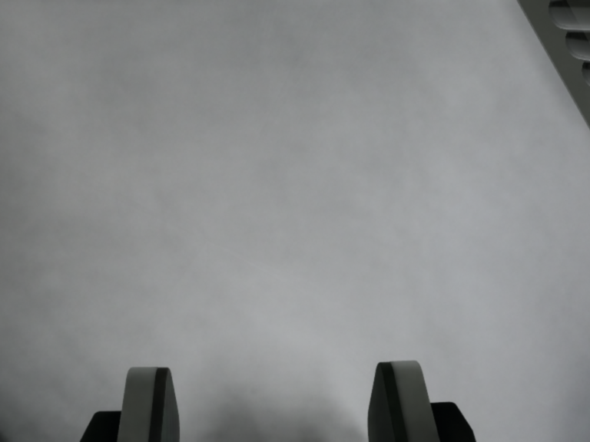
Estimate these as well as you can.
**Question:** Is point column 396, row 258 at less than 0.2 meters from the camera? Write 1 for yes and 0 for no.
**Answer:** 0

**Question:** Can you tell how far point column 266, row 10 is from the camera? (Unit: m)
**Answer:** About 0.260 meters.

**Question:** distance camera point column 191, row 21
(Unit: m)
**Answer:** Depth: 0.260 meters.

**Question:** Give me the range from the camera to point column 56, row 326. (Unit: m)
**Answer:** 0.297 meters.

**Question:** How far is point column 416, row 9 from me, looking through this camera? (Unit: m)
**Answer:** The camera is 0.262 meters from point column 416, row 9.

